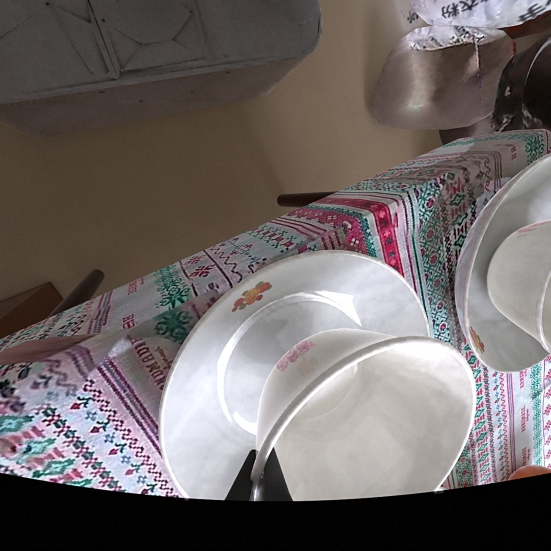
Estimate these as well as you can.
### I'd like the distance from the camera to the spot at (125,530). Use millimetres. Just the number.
18

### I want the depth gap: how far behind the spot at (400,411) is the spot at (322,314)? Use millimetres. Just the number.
35

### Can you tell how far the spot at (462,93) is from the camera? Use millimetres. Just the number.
679

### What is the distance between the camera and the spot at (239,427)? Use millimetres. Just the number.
194

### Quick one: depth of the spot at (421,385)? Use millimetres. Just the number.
150

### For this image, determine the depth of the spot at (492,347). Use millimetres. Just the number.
256

